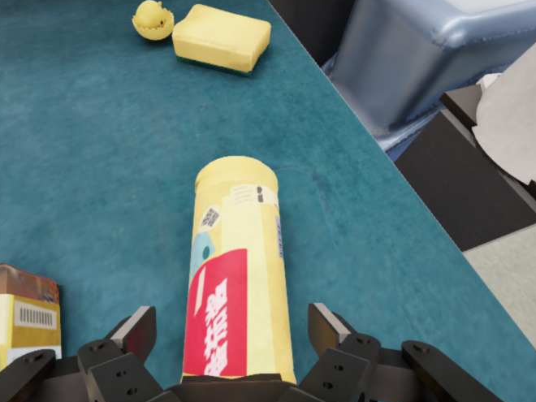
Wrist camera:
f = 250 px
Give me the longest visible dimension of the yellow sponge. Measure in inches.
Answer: 4.3 in
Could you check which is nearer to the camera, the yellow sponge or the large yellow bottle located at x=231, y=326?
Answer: The large yellow bottle
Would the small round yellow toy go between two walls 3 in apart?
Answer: Yep
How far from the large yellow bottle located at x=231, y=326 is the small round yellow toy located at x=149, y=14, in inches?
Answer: 13.6 in
